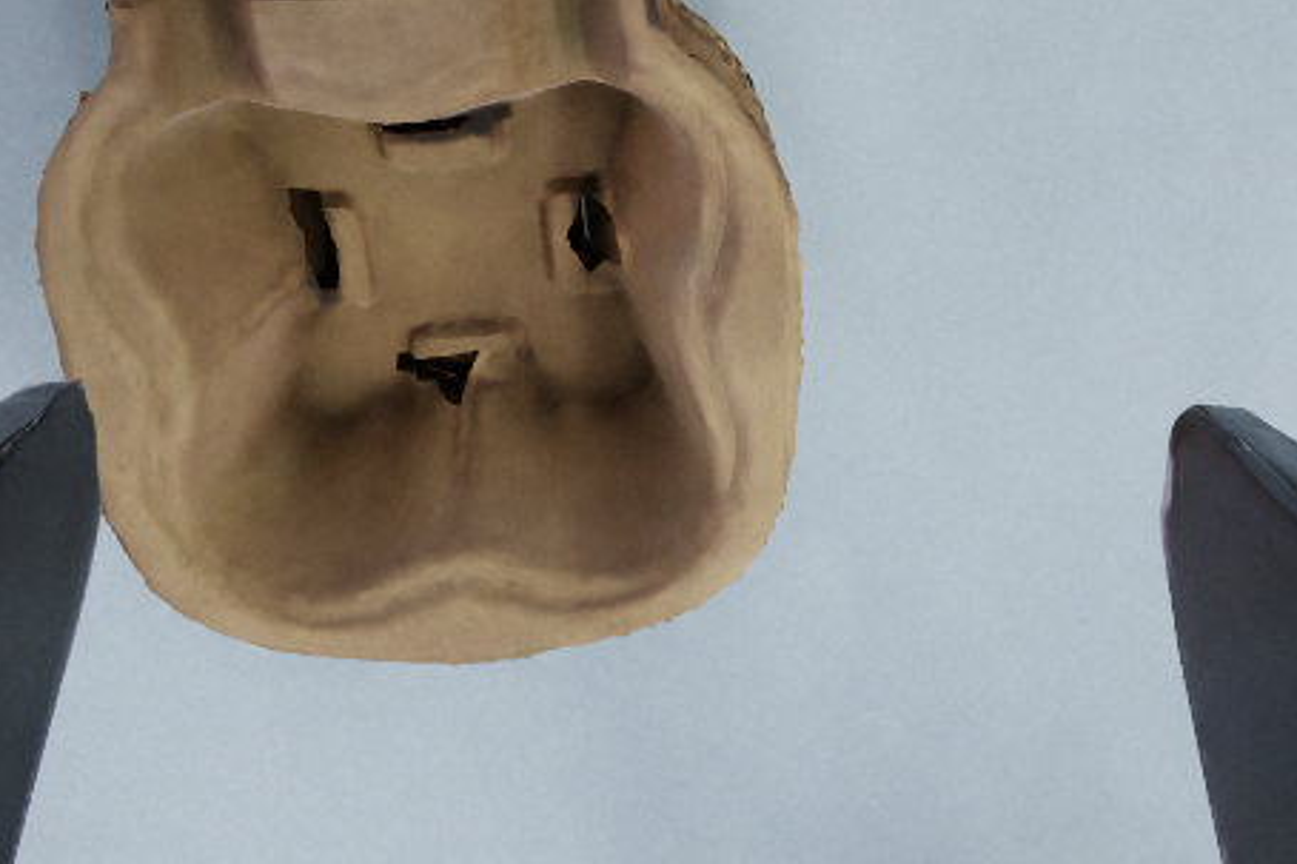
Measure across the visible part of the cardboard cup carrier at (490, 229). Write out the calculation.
True size: about 10.6 cm
Edge pixels: (40, 268), (794, 204)
Size in pixels = sqrt((794 - 40)^2 + (268 - 204)^2) = 757 px
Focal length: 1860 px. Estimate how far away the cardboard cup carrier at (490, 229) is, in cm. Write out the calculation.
Depth = focal length * true size / size in pixels = 1860 * 10.6 / 757 = 26.0 cm
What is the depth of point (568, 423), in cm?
31.3
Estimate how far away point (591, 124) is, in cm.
29.7
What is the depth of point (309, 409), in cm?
31.7
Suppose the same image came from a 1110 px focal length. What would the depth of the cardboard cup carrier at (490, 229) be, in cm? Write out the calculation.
Depth = focal length * true size / size in pixels = 1110 * 10.6 / 757 = 15.5 cm
